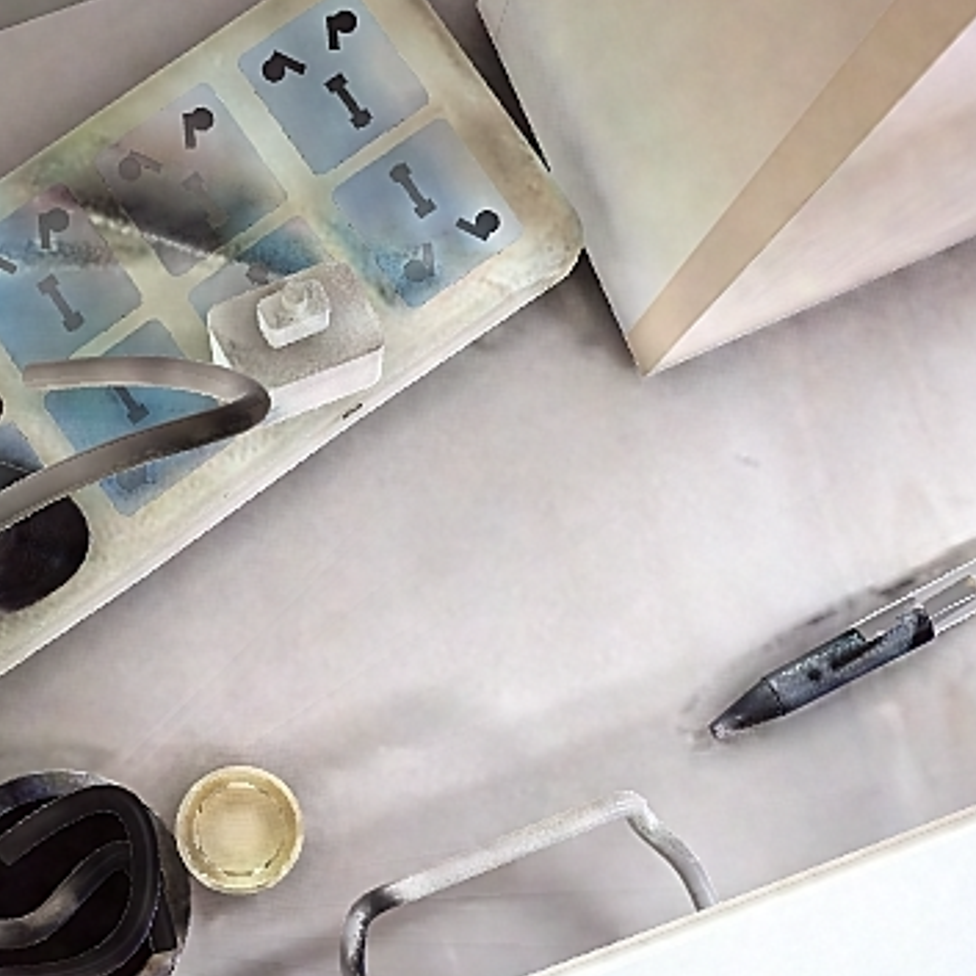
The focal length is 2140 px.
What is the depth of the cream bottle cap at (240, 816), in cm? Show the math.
Real span ≈ 3.1 cm
Edge pixels: (240, 766), (240, 893)
Span in the image = 893 - 766 = 127 px
Distance = focal length × real span / span in the image = 2140 × 3.1 / 127 = 52.2 cm
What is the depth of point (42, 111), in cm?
54.0
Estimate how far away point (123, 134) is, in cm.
50.6
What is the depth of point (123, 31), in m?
0.543
